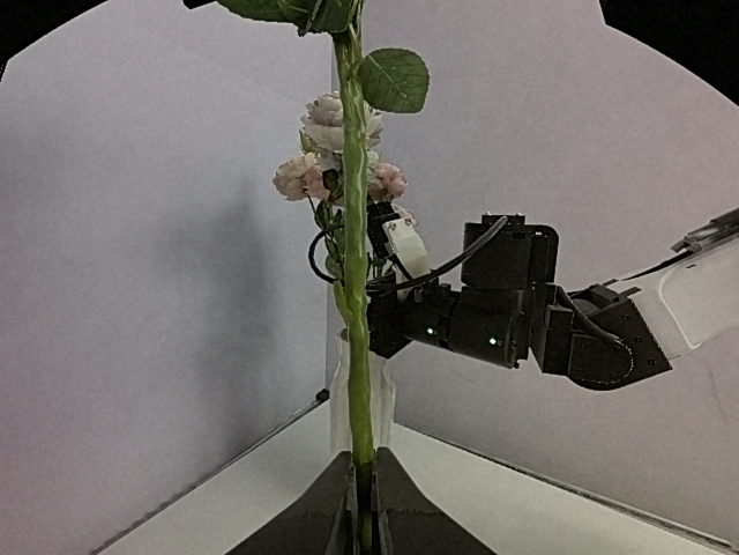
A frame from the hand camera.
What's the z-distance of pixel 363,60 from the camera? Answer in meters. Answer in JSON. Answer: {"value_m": 0.083}
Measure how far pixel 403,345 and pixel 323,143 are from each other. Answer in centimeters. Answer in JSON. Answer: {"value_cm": 20.6}
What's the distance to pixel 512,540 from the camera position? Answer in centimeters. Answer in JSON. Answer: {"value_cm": 41.7}
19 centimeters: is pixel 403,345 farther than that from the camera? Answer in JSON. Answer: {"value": true}
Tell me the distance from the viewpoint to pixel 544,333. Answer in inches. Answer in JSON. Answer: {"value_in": 10.0}
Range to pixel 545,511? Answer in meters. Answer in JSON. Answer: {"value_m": 0.461}
